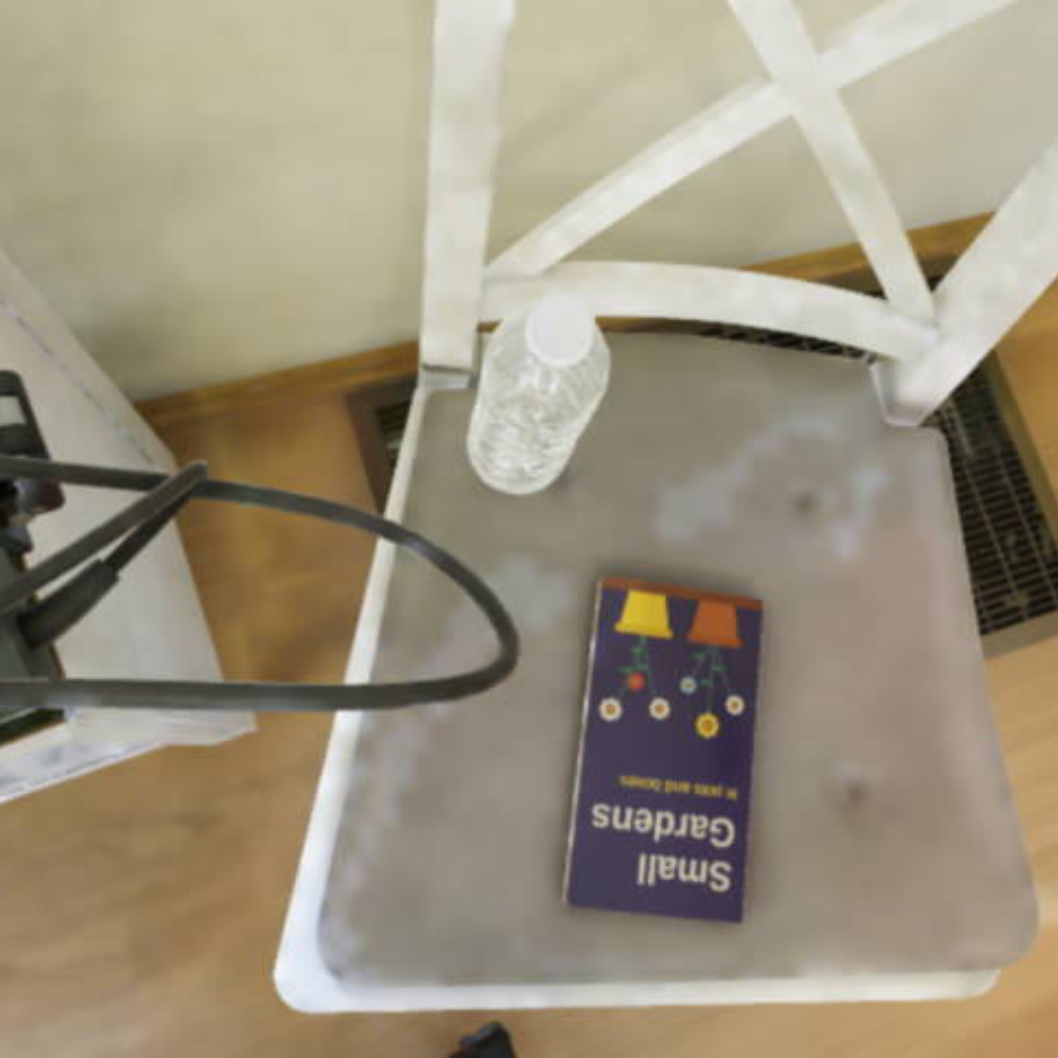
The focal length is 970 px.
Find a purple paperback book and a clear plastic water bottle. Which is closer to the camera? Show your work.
Purple paperback book: at (664, 840), depth ≈ 55.6 cm
Clear plastic water bottle: at (536, 435), depth ≈ 50.0 cm
Compare the depths: 50.0 < 55.6
Closer: clear plastic water bottle
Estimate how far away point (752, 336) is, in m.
1.235
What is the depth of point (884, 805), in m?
0.613
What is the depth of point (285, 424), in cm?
110.2
